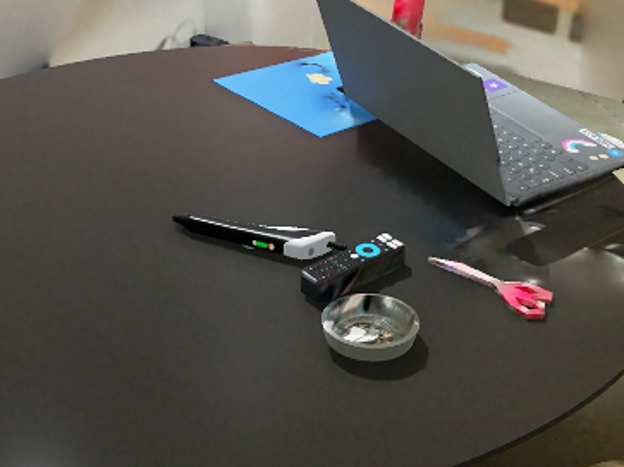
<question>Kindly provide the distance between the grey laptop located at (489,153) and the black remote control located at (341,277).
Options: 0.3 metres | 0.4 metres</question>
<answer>0.3 metres</answer>
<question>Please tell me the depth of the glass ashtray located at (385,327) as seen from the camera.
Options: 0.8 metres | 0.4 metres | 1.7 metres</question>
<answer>1.7 metres</answer>
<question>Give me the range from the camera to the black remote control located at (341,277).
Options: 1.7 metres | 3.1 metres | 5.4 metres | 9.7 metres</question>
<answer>1.7 metres</answer>
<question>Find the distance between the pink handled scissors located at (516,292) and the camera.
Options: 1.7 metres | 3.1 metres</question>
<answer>1.7 metres</answer>
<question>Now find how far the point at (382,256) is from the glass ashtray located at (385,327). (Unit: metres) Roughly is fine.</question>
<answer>0.1 metres</answer>
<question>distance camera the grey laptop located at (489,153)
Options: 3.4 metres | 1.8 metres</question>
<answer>1.8 metres</answer>
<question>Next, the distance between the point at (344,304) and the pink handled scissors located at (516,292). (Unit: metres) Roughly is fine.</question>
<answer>0.2 metres</answer>
